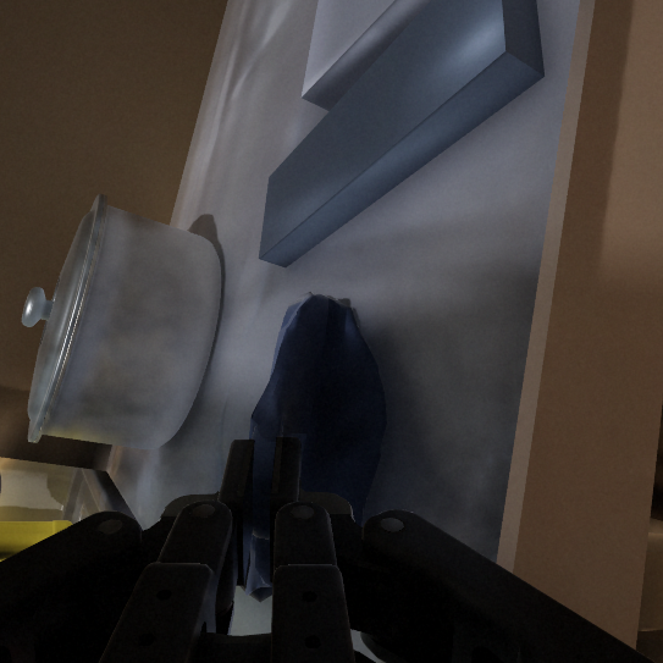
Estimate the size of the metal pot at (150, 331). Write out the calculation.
Actual size ~ 15.2 cm
Opposite edges: (109, 444), (171, 226)
Size in pixels = sqrt((171 - 109)**2 + (444 - 226)**2) = 227 px
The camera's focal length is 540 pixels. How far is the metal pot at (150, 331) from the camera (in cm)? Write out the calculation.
Depth = focal length * actual size / size in pixels = 540 * 15.2 / 227 = 36.2 cm
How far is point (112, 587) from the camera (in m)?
0.107
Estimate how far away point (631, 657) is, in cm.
7.9
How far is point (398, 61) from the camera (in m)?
0.199
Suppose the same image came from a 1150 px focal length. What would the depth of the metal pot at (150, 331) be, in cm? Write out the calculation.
Depth = focal length * actual size / size in pixels = 1150 * 15.2 / 227 = 77.0 cm
